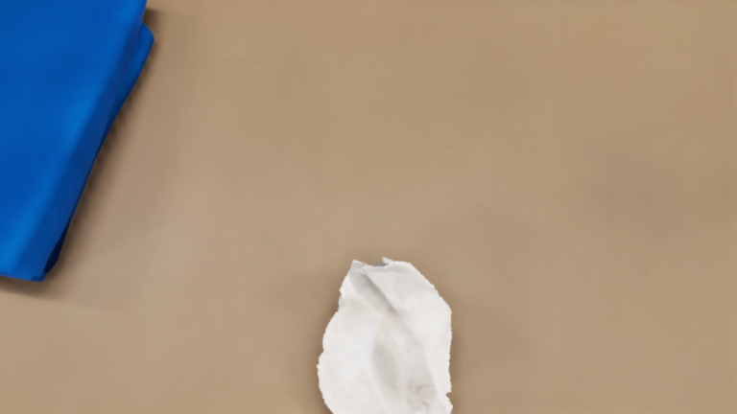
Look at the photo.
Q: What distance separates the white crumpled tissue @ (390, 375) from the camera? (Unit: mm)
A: approximately 258 millimetres
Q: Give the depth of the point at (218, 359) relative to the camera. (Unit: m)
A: approximately 0.27 metres
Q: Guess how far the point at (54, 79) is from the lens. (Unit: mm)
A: approximately 281 millimetres
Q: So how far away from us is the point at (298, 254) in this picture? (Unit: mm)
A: approximately 289 millimetres
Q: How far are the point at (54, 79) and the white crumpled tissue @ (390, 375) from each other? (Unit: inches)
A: approximately 9 inches
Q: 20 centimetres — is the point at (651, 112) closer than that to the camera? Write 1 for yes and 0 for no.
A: 0
